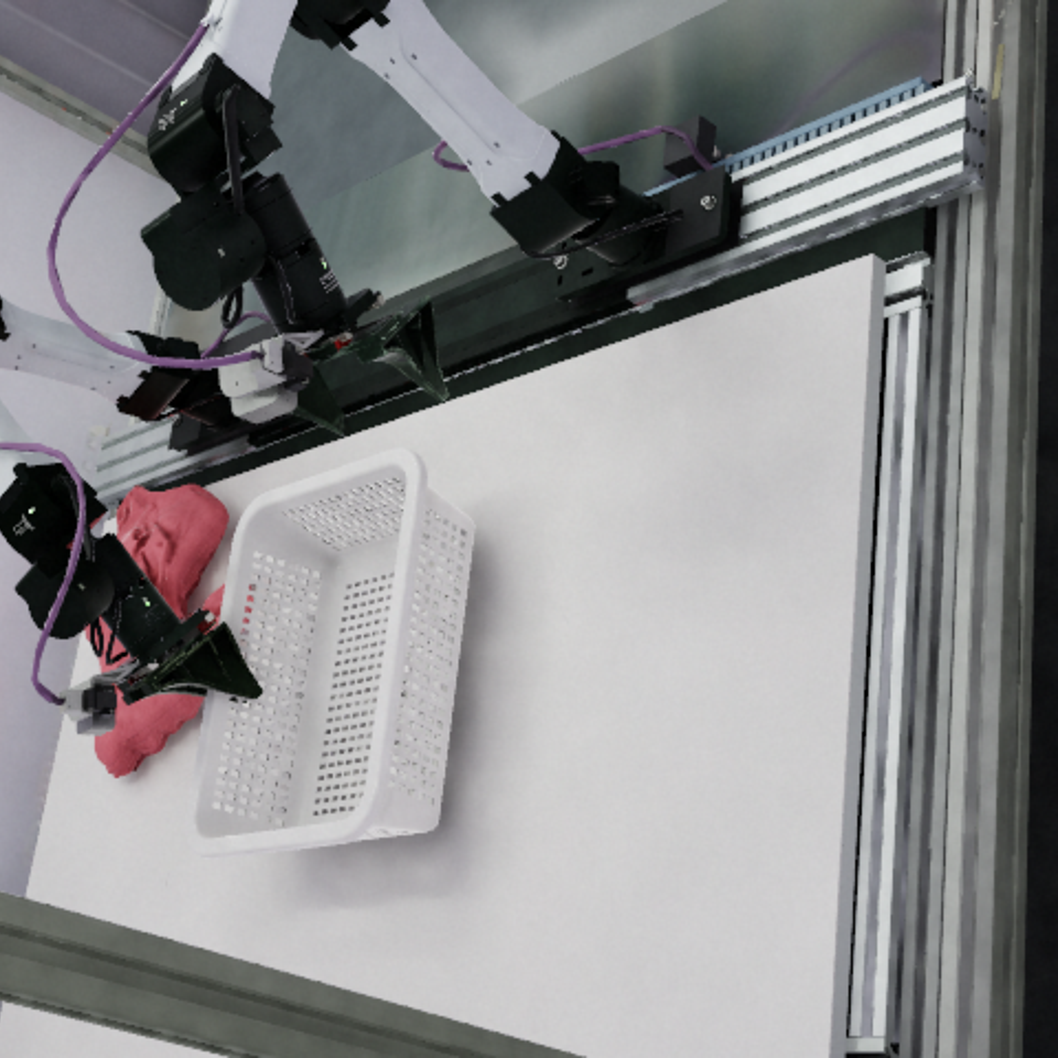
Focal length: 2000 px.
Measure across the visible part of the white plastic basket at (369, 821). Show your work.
Physical span ≈ 35.8 cm
Edges: (308, 848), (357, 460)
Span in pixels = √((357 - 308)² + (848 - 460)²) = 391 px
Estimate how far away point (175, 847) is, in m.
2.041
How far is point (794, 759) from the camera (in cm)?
146.4
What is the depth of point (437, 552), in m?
1.768
